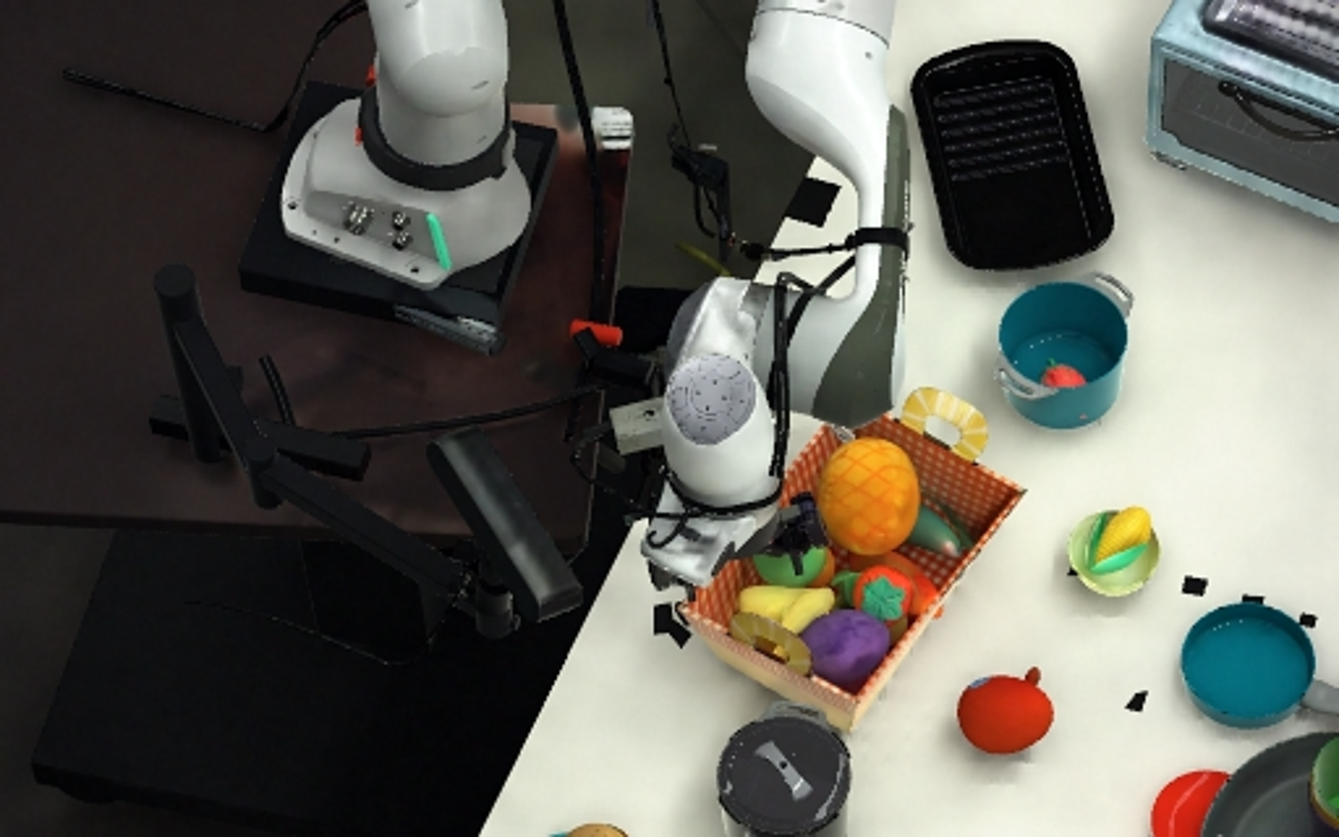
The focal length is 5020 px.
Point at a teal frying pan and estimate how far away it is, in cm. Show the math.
Pixel: (1243, 670)
Edge pixels: (1182, 677), (1315, 654)
Size in pixels = √((1315 - 1182)² + (677 - 654)²) = 135 px
Actual size ≈ 11.5 cm
Distance from the camera = focal length × actual size / size in pixels = 5020 × 11.5 / 135 = 427.6 cm
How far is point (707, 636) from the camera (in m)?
4.282
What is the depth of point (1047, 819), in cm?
423.5
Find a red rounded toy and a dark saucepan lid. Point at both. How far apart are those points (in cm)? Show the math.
Red rounded toy: at (987, 723), depth ≈ 422.2 cm
Dark saucepan lid: at (785, 788), depth ≈ 415.5 cm
Difference across the image ≈ 17.8 cm
Depth difference = 422.2 - 415.5 = 6.7 cm
Total distance = √(difference across the image² + depth difference²) = √(17.8² + 6.7²) = 19.0 cm
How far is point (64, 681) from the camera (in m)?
5.085
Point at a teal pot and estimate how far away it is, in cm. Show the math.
Pixel: (1060, 328)
Edge pixels: (1049, 428), (1071, 279)
Size in pixels = √((1071 - 1049)² + (428 - 279)²) = 151 px
Actual size ≈ 13.3 cm
Distance from the camera = focal length × actual size / size in pixels = 5020 × 13.3 / 151 = 442.2 cm
